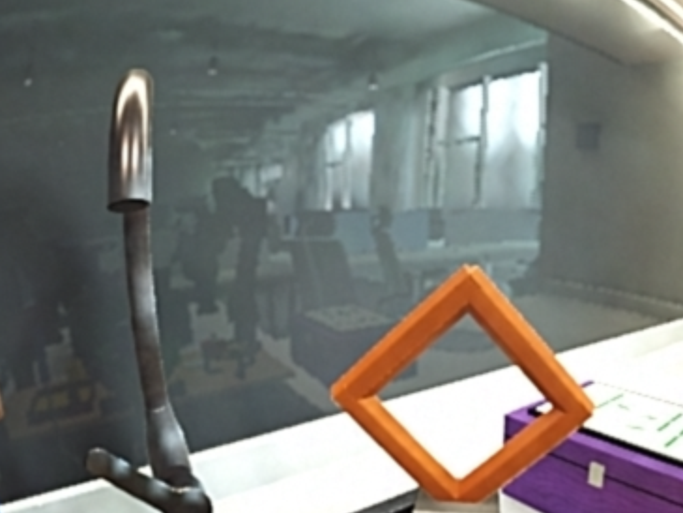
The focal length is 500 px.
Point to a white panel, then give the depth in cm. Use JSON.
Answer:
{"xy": [663, 440], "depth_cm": 33.0}

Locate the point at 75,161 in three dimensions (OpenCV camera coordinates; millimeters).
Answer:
(-252, -98, 427)

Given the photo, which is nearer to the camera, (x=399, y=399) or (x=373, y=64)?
(x=373, y=64)

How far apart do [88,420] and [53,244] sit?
0.168 meters

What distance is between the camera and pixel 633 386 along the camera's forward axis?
714 millimetres

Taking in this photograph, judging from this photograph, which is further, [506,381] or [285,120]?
[506,381]

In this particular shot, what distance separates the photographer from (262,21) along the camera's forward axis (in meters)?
0.496

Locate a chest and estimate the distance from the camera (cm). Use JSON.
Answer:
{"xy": [609, 485], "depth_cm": 33.5}

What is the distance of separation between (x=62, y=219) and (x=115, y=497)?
26.8cm

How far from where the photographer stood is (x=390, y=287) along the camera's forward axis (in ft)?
1.946

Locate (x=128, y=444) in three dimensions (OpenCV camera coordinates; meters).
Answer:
(-0.228, 0.173, 0.457)

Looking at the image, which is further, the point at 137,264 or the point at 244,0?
the point at 244,0

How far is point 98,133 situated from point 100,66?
0.065m

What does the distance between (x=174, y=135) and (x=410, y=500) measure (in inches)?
16.99

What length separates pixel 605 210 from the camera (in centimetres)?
78.4

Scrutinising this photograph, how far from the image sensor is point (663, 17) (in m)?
0.842

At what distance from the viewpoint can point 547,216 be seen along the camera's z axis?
0.713 m

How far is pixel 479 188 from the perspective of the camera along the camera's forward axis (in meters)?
0.646

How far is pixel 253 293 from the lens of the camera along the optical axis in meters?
0.516
